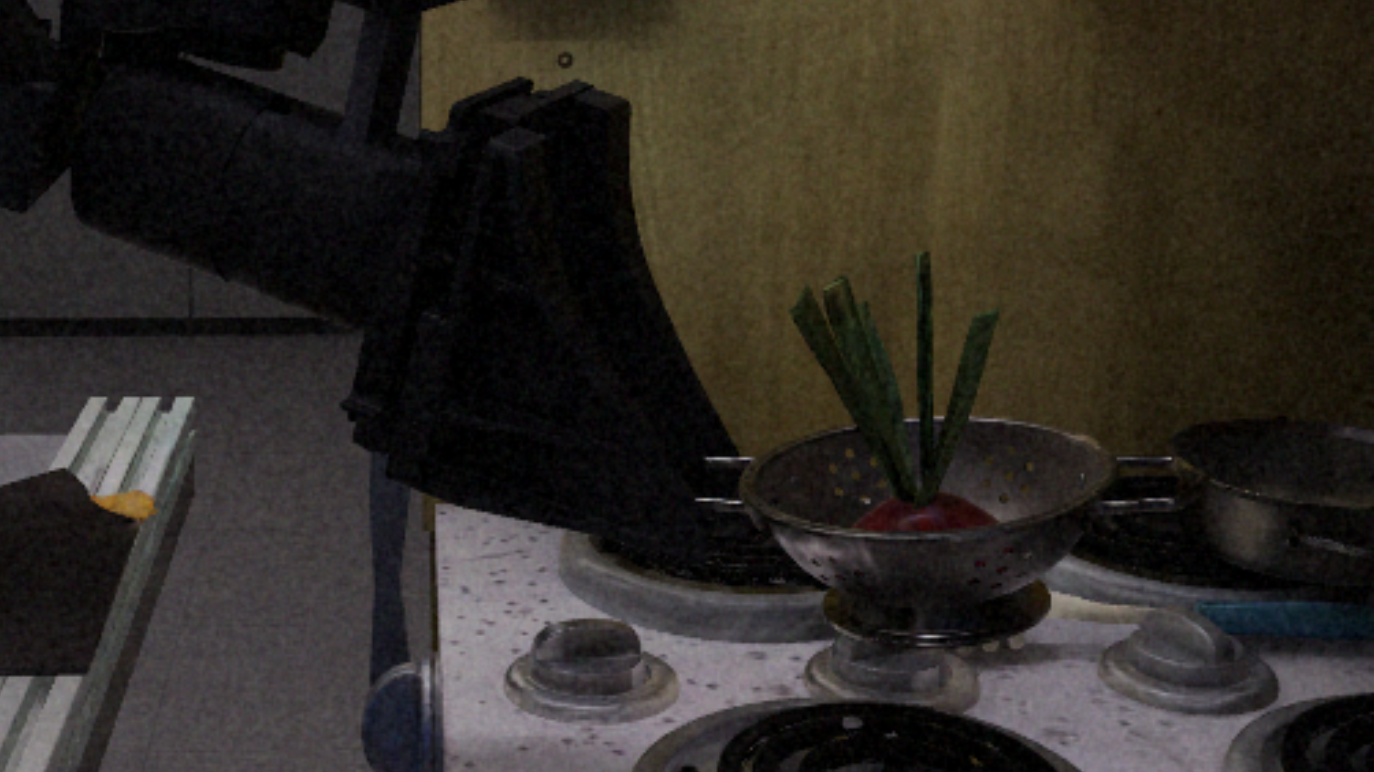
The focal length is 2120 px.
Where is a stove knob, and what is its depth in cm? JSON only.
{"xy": [614, 661], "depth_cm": 65.6}
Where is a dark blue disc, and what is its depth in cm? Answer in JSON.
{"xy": [384, 743], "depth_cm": 77.2}
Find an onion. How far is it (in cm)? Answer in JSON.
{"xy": [855, 359], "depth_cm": 54.8}
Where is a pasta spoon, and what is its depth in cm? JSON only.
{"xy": [1353, 625], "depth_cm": 69.3}
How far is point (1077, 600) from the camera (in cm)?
69.5
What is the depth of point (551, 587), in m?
0.750
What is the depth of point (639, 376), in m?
0.597
